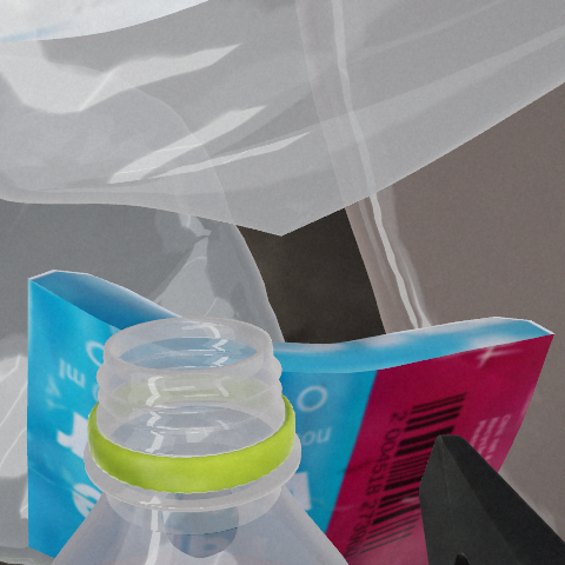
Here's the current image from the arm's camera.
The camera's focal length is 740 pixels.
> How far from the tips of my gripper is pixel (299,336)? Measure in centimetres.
~9.1 centimeters
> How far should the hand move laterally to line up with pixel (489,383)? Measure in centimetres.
Right by 5.5 centimeters
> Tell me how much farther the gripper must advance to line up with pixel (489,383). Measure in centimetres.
~3.2 centimeters
